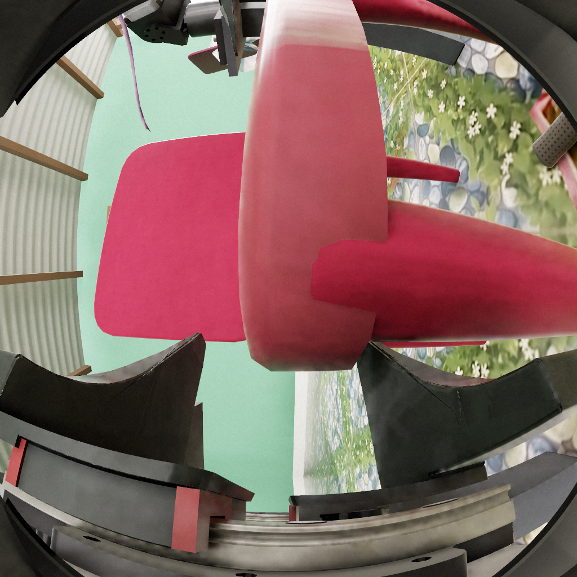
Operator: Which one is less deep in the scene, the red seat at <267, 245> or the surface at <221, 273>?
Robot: the red seat at <267, 245>
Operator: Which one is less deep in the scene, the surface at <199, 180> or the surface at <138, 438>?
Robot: the surface at <138, 438>
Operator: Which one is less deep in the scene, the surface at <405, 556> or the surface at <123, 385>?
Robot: the surface at <405, 556>
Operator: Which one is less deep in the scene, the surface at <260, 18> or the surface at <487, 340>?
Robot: the surface at <487, 340>
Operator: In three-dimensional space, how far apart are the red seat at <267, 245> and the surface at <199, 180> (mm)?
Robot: 343 millimetres
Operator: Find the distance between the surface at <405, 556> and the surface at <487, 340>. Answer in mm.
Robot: 84 millimetres
